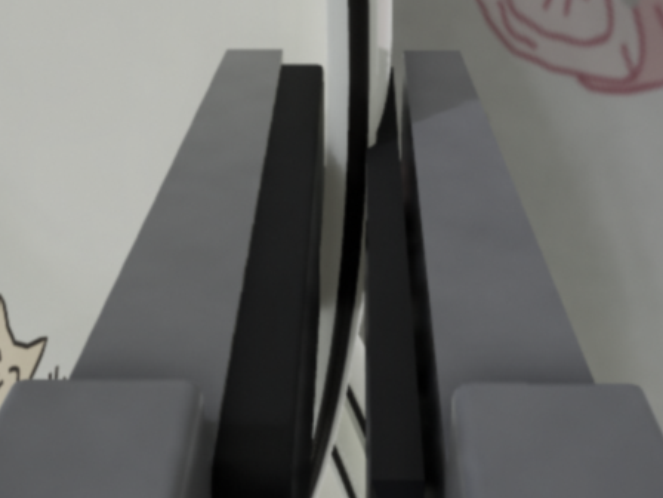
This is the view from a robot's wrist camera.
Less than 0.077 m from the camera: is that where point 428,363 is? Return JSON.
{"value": true}
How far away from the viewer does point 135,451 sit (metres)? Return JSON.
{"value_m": 0.035}
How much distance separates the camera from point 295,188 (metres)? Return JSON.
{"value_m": 0.061}
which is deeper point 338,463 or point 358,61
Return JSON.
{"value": "point 338,463"}
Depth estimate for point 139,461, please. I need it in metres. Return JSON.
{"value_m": 0.034}
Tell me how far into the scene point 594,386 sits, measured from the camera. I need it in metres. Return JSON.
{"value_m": 0.038}
